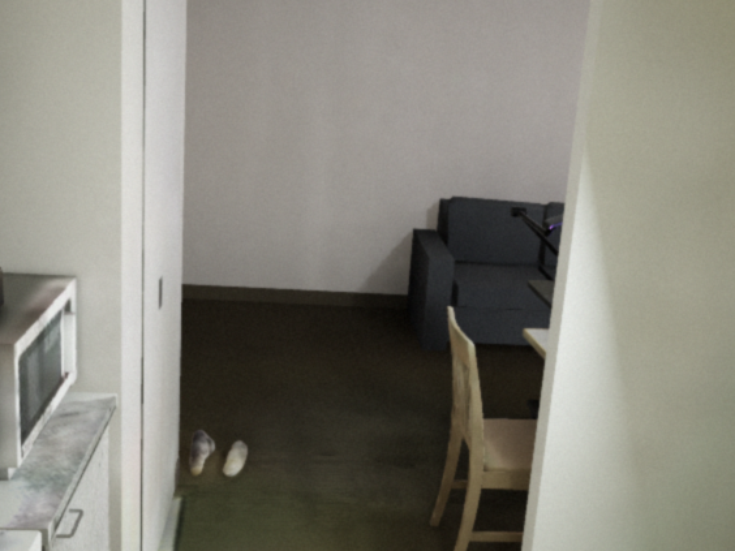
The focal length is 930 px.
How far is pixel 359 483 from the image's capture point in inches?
154.80

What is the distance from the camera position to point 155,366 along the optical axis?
3.03m

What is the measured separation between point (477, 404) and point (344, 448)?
51.25 inches

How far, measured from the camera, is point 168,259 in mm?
3220

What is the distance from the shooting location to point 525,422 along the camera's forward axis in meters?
3.55

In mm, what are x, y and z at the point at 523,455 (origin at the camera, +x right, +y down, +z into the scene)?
(550, 635, 3266)

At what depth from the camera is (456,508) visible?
378.1 cm

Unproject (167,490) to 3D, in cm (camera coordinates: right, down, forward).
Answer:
(-75.4, 81.1, 350.2)

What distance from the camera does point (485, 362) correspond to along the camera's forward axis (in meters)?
5.52

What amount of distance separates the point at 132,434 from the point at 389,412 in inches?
86.74

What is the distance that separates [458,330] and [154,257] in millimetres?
1039

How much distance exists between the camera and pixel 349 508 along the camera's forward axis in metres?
3.72

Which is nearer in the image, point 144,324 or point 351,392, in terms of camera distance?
point 144,324

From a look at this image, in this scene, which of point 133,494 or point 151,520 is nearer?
point 133,494

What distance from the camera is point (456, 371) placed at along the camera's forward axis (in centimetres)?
346.5

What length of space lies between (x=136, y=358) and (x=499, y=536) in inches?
56.45

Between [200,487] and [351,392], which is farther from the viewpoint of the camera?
[351,392]
